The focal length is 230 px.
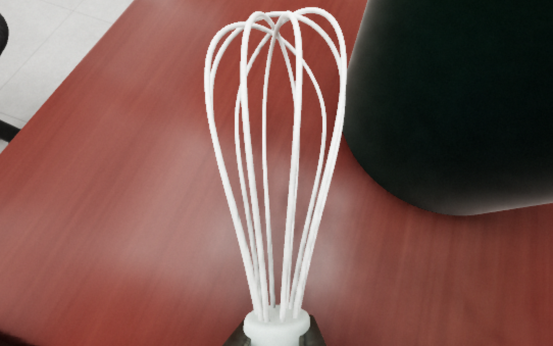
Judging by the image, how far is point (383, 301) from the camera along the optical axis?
0.401 ft

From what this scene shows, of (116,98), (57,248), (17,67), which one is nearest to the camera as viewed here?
(57,248)

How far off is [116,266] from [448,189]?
0.182m

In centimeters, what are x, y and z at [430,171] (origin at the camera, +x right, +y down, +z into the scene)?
(7.2, 0.0, 10.0)

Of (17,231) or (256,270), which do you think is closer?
(256,270)

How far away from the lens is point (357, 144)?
0.139 metres

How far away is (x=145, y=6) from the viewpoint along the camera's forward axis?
0.674 ft

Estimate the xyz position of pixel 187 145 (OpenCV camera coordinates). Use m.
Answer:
(-0.059, -0.018, 0.160)

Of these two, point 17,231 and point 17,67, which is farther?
point 17,67

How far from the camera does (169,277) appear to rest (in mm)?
132

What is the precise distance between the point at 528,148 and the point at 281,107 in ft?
0.440

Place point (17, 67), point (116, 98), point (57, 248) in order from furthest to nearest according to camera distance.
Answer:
1. point (17, 67)
2. point (116, 98)
3. point (57, 248)

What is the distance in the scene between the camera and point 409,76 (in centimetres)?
8.0

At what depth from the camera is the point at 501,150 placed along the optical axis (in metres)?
0.069

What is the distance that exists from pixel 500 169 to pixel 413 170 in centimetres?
3.5

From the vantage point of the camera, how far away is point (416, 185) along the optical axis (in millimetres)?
115

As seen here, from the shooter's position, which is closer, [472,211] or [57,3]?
[472,211]

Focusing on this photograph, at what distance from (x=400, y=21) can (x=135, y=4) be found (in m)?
0.222

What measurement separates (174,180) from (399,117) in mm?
134

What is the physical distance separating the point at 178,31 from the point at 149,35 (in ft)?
0.072

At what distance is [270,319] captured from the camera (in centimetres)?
6.5

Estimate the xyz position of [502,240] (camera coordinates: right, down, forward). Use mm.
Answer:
(145, 44, 131)

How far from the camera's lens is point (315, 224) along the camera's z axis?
67 mm
